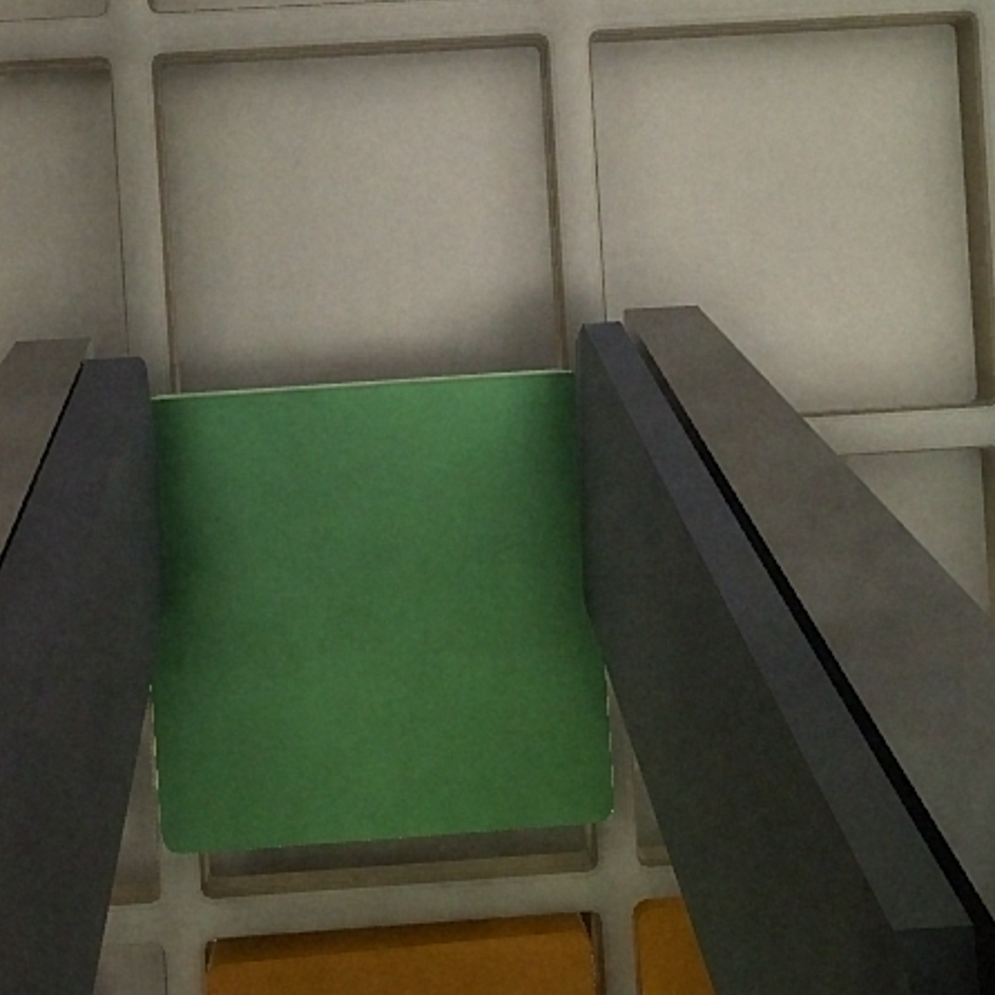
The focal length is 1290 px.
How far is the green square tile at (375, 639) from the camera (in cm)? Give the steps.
Physical span ≈ 2.6 cm
Endpoints: (358, 381), (389, 838)
Apparent span = √((389 − 358)² + (838 − 381)²) = 458 px
Depth = focal length × physical span ÷ apparent span = 1290 × 2.6 ÷ 458 = 7.3 cm
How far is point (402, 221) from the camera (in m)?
0.090
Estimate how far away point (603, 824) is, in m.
0.087
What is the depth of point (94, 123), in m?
0.089
